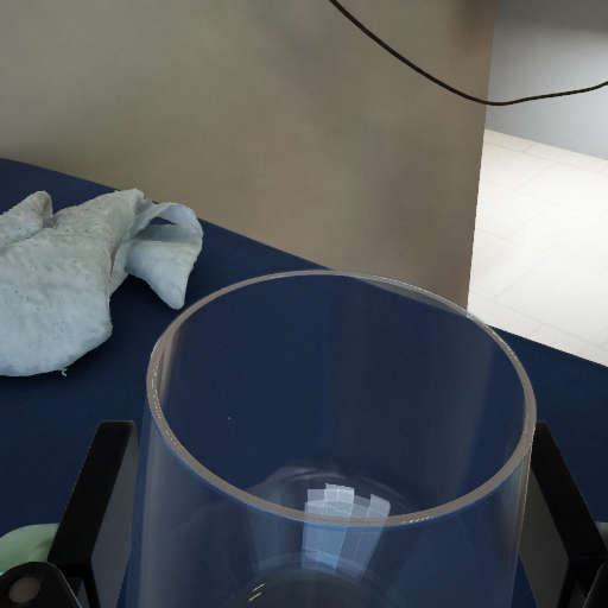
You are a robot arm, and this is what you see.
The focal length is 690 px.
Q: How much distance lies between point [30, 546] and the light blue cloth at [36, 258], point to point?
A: 18.0 centimeters
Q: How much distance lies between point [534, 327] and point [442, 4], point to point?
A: 111.6 centimeters
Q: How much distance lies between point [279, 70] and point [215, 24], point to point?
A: 9.2 centimeters
